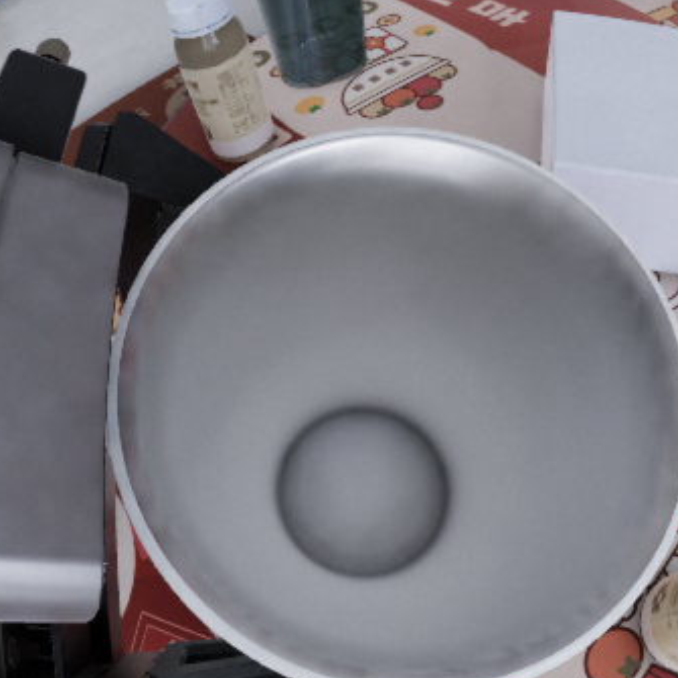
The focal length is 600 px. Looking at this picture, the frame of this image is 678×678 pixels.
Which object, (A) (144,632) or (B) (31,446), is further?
(A) (144,632)

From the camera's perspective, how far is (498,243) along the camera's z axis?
115 millimetres

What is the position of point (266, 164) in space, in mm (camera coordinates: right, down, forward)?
(-12, -28, 96)

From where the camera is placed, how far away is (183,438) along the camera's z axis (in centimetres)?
10.2

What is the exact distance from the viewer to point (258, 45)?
0.41 metres

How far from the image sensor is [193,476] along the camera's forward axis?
10.1 centimetres

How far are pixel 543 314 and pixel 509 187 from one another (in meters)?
0.03

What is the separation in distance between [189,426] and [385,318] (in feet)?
0.21

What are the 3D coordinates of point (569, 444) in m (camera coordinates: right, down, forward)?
(0.047, 0.022, 0.116)

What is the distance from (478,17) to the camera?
0.39 meters

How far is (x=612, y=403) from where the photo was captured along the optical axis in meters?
0.10

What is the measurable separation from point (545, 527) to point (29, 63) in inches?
4.61

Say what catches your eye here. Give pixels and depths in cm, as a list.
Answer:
- white cup (306, 336): 14.9 cm
- white box (650, 124): 22.6 cm

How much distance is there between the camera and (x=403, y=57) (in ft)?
1.23

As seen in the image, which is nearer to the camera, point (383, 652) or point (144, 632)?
point (383, 652)

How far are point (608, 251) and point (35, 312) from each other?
88 mm

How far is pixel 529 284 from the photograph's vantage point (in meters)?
0.12
